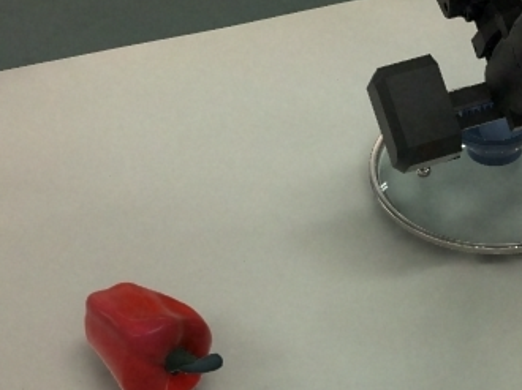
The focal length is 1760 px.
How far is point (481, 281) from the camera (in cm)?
110.7
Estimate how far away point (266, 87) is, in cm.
126.1
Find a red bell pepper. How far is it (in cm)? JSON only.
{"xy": [152, 367], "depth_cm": 101.1}
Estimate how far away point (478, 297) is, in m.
1.097
